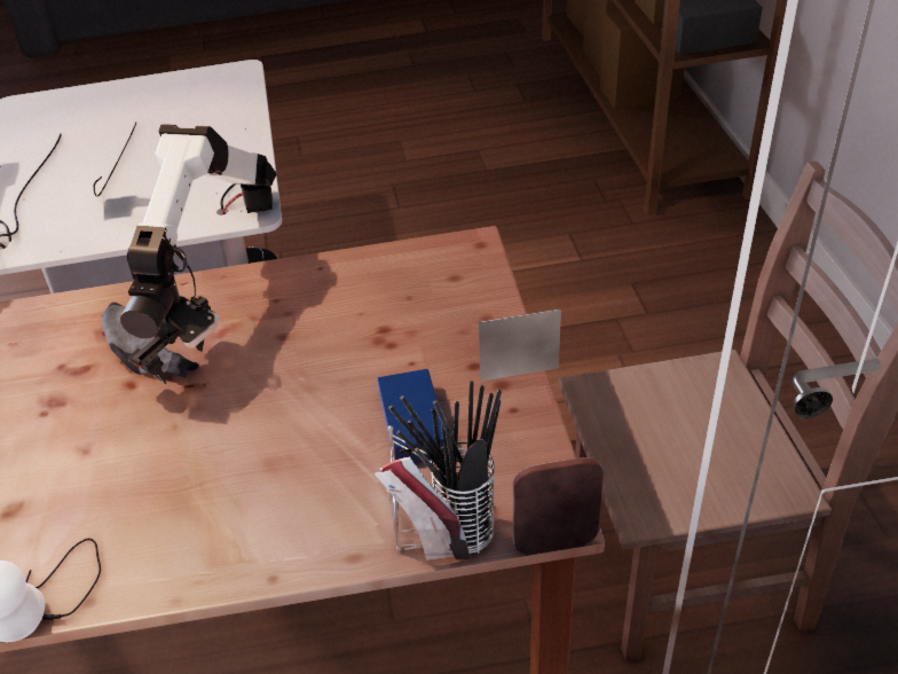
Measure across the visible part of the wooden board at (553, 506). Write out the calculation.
Real span ~ 12.5 cm
Edges: (513, 506), (601, 506)
Apparent span = 601 - 513 = 88 px
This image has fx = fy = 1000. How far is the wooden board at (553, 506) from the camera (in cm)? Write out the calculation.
Distance = focal length * real span / apparent span = 1000 * 12.5 / 88 = 142.0 cm
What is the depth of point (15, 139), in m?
2.388
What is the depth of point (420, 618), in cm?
214.8
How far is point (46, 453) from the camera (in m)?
1.636
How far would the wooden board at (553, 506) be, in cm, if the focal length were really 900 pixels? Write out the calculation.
Distance = focal length * real span / apparent span = 900 * 12.5 / 88 = 127.8 cm
